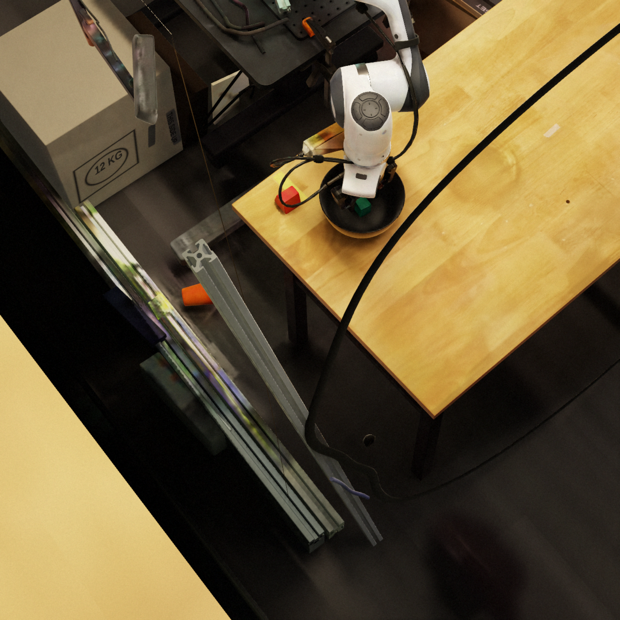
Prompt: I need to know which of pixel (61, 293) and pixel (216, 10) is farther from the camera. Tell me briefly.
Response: Pixel (61, 293) is deeper.

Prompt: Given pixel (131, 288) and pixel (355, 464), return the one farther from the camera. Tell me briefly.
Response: Pixel (131, 288) is further.

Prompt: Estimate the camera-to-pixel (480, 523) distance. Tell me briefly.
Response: Pixel (480, 523) sits about 3.35 meters away.

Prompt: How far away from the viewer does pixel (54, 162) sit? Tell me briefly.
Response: 3.41 meters from the camera.

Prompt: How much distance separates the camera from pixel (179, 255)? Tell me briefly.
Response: 3.53 meters, roughly.

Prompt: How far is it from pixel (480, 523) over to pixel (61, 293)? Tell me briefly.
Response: 1.20 meters or so.

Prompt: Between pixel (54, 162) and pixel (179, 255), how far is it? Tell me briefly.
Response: About 0.39 meters.

